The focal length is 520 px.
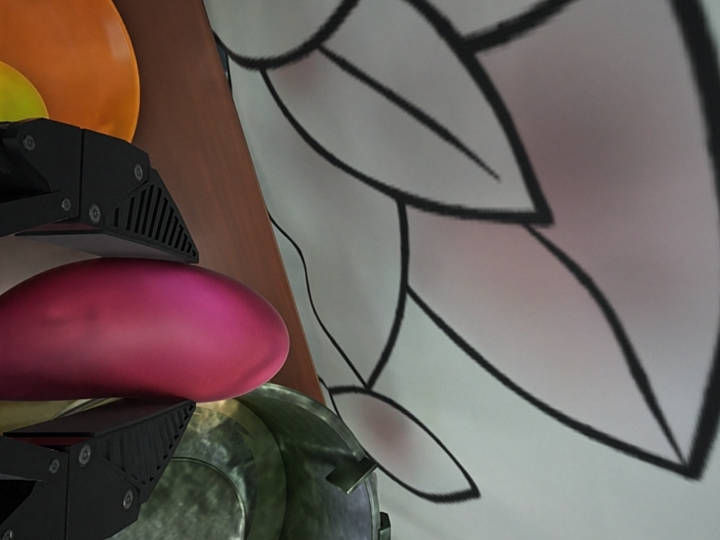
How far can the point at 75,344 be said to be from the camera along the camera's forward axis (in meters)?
0.16

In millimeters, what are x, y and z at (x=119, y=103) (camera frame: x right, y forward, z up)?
(-162, 350, 113)

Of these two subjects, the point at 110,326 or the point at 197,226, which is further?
the point at 197,226

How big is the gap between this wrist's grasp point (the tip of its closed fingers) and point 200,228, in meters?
0.22

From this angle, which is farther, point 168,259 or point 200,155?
point 200,155

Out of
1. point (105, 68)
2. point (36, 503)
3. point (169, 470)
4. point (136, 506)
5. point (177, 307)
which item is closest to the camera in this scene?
point (36, 503)

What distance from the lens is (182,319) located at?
0.17m

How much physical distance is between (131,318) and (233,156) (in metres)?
0.28

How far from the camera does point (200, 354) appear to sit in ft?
0.58

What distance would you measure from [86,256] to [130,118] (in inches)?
3.89

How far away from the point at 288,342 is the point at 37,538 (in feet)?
0.38

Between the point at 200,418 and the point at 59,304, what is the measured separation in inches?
7.45

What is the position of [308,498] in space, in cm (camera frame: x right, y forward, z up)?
(-3.6, 36.1, -15.9)

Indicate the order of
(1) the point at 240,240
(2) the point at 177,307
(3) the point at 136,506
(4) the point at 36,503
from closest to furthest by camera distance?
(4) the point at 36,503 < (3) the point at 136,506 < (2) the point at 177,307 < (1) the point at 240,240

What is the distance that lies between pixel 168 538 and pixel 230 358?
0.20m

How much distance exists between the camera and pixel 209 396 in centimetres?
19.3

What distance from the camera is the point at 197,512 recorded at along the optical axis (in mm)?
333

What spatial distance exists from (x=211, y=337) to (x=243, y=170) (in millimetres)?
271

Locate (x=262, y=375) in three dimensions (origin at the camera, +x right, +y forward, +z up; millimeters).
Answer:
(-38, 203, -41)

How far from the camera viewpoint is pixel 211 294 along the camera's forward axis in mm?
185

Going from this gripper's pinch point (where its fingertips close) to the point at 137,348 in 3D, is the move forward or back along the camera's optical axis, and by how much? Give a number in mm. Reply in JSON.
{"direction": "back", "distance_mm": 35}

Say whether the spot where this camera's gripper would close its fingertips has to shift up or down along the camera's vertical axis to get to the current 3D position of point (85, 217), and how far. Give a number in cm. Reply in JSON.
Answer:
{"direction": "up", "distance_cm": 3.6}

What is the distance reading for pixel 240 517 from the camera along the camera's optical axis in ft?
1.15

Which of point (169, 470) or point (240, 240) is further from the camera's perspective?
point (240, 240)

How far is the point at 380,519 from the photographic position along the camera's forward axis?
0.34m

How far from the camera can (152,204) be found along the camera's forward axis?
16.4 centimetres

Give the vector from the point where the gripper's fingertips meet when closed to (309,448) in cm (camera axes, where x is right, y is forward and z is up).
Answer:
(4.1, 14.1, -9.5)
